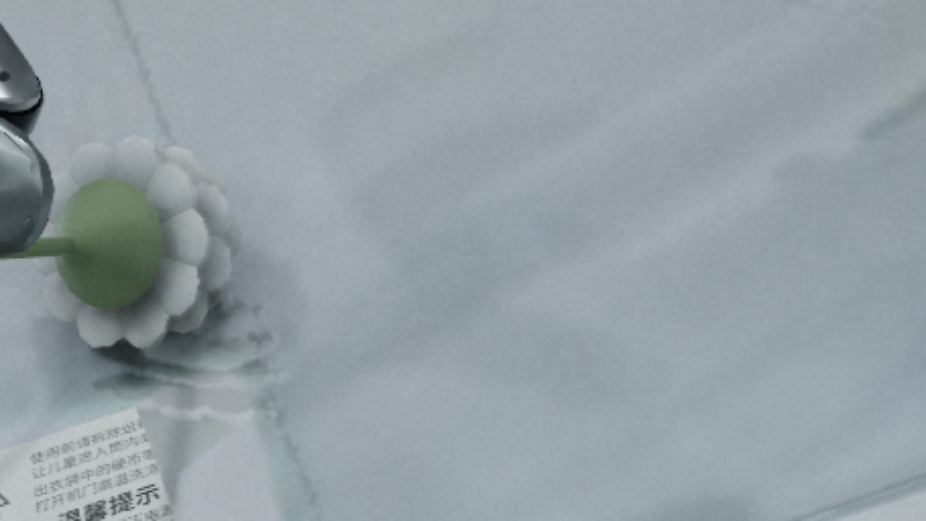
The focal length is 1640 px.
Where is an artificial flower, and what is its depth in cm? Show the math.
Pixel: (117, 208)
Edges: (55, 317), (142, 136)
Size in the image = sqrt((142 - 55)^2 + (317 - 136)^2) = 201 px
True size: about 5.4 cm
Depth = focal length * true size / size in the image = 1640 * 5.4 / 201 = 44.1 cm
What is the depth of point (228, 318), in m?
0.45
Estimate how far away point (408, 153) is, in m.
0.49
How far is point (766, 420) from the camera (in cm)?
39.4
